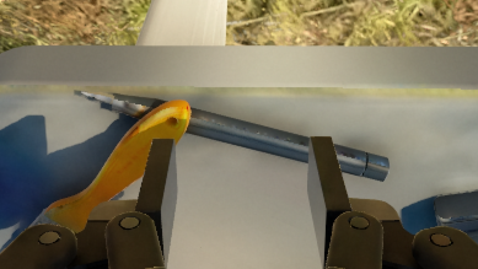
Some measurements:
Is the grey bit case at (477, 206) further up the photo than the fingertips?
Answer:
no
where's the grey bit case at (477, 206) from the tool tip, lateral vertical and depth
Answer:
right by 0.111 m; down by 0.069 m; forward by 0.072 m
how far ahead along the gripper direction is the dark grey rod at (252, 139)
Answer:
~0.075 m
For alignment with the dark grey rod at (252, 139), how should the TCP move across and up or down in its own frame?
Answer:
right by 0.006 m; down by 0.035 m
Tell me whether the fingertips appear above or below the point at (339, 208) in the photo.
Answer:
above
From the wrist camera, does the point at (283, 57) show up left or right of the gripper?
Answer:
right
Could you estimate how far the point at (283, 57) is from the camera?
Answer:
~0.302 m
